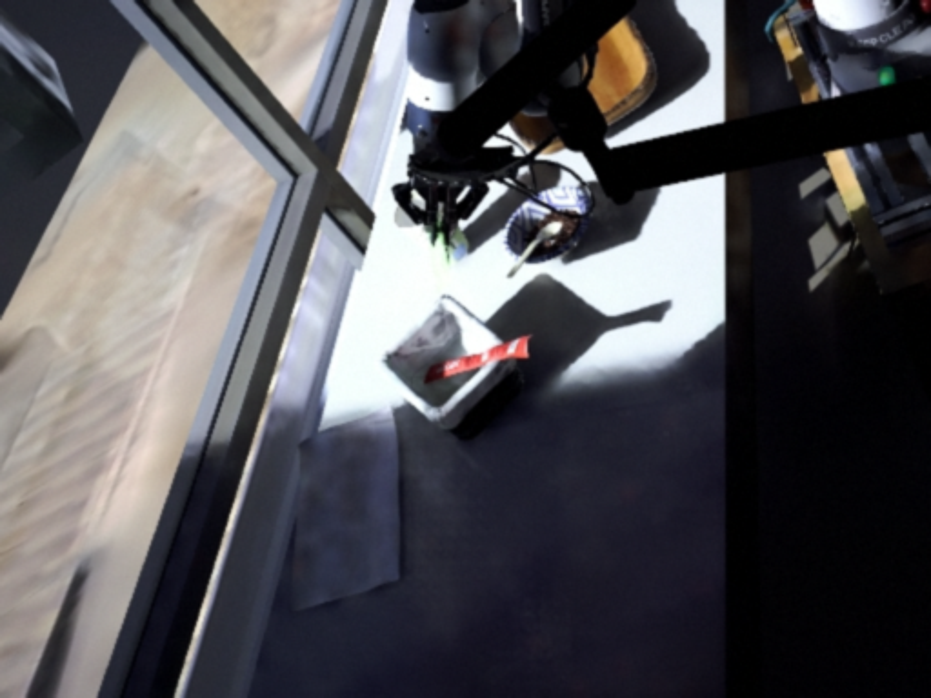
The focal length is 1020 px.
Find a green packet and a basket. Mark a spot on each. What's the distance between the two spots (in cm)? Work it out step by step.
Green packet: pixel (437, 253), depth ~ 141.0 cm
Basket: pixel (484, 411), depth ~ 139.7 cm
Offset in the image plane ~ 22.8 cm
Depth offset = 141.0 - 139.7 = 1.3 cm
Total distance = sqrt(offset in the image plane**2 + depth offset**2) = sqrt(22.8**2 + 1.3**2) = 22.8 cm
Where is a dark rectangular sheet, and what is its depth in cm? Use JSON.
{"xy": [357, 471], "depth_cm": 149.7}
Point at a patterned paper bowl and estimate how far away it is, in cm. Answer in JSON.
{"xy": [511, 233], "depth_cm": 158.6}
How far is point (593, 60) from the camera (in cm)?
114.7
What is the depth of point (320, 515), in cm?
148.2
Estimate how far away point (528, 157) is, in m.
1.168
